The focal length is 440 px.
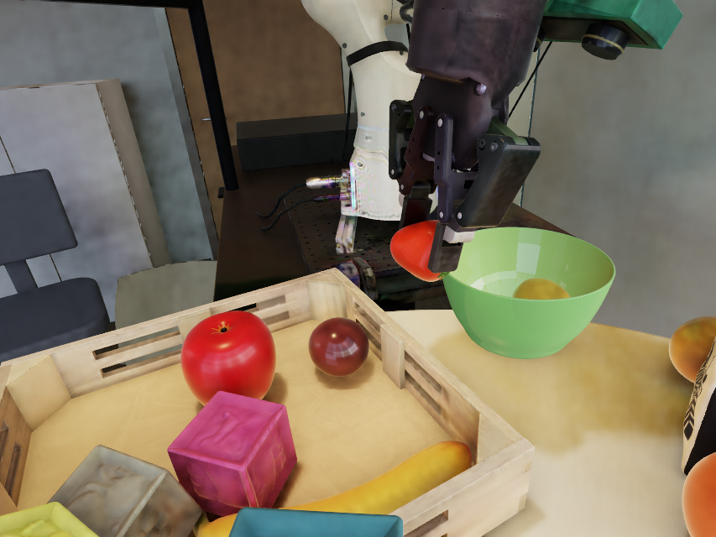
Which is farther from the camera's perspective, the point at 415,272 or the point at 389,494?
the point at 415,272

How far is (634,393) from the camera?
355 mm

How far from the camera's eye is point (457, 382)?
0.30m

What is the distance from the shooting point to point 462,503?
0.24m

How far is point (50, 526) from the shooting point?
20.9 cm

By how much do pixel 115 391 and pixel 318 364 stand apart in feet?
0.61

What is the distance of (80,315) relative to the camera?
140.2cm

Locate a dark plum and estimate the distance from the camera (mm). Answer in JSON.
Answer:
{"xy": [333, 341], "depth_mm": 365}

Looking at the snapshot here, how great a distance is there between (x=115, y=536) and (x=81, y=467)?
5.2cm

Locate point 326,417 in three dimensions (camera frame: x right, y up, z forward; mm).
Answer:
(-24, -118, 349)

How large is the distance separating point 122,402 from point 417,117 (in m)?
0.34

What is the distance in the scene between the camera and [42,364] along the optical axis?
0.36 m

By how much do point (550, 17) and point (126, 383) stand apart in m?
0.45

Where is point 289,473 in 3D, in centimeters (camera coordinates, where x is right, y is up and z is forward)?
(-4.7, -14.1, 30.3)

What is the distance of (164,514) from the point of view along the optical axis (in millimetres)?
244

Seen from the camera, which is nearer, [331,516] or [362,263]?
[331,516]

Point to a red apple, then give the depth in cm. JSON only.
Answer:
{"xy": [237, 338], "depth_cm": 33.3}

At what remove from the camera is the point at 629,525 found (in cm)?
26.1
